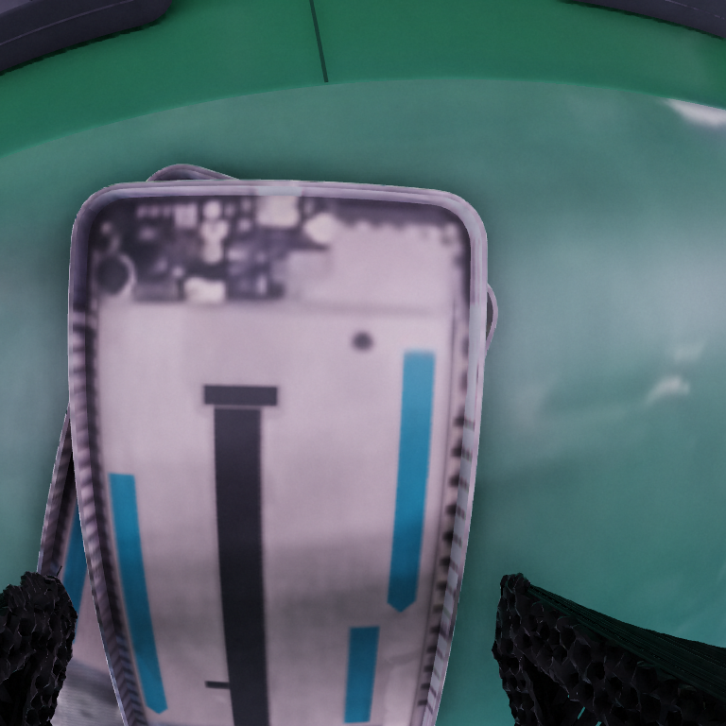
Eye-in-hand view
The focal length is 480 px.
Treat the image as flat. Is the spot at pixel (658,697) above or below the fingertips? The spot at pixel (658,697) appears below the fingertips in the image.
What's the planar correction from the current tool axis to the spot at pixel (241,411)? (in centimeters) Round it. The gripper should go 1 centimeter to the left and 4 centimeters up.
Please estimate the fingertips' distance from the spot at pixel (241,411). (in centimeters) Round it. The gap is 4 centimeters.
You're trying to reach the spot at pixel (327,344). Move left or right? Right, judging by the image.
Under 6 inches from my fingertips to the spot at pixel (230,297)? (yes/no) Yes
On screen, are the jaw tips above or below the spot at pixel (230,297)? The jaw tips appear below the spot at pixel (230,297) in the image.
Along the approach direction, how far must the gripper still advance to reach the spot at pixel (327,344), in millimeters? Close to 12 millimeters.
